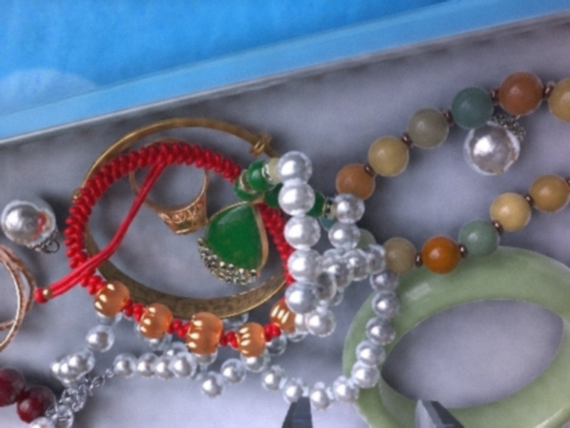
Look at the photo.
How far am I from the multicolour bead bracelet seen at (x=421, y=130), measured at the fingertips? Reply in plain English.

0.074m away.

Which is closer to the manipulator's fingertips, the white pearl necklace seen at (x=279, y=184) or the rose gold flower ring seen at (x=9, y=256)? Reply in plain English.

It's the white pearl necklace.

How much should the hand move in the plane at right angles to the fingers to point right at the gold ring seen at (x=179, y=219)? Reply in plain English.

Adjust 0.041m to the left and 0.009m up.

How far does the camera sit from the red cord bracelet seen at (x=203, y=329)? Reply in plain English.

It's roughly 0.156m from the lens.

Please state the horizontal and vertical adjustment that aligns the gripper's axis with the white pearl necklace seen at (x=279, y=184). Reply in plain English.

The sideways and vertical offset from the gripper's axis to the white pearl necklace seen at (x=279, y=184) is 0.014m to the left and 0.020m up.

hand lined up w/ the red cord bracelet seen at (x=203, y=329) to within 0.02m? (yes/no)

no

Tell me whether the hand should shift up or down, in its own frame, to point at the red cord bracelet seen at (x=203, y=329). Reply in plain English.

In the gripper's frame, pointing straight at the red cord bracelet seen at (x=203, y=329) requires the gripper to move down.

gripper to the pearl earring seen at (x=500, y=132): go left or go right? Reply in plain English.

Looks like right.

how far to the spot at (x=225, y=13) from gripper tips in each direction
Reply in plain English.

I'd say 0.027m to the left, 0.062m up and 0.068m forward.

